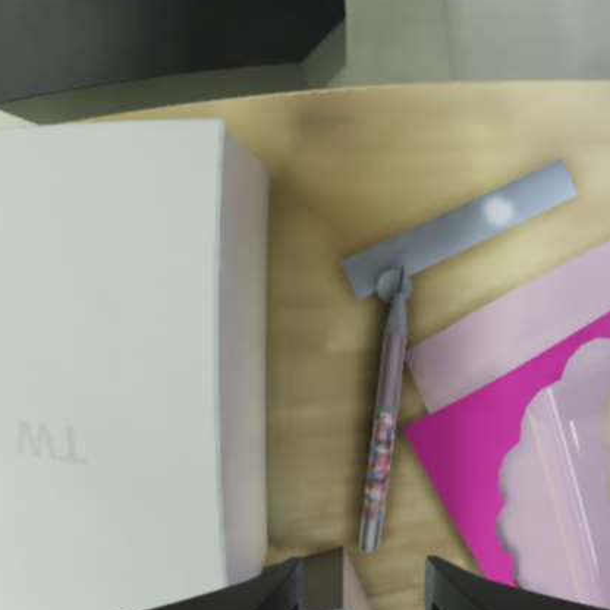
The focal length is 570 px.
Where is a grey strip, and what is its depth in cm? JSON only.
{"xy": [502, 210], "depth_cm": 25.8}
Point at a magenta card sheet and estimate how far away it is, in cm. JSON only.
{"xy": [474, 453], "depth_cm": 26.0}
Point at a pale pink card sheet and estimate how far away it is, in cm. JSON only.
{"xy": [452, 377], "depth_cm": 26.0}
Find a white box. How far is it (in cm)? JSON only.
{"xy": [37, 465], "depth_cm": 15.7}
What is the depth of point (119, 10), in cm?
71.0
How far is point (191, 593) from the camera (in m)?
0.159
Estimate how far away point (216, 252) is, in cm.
15.5
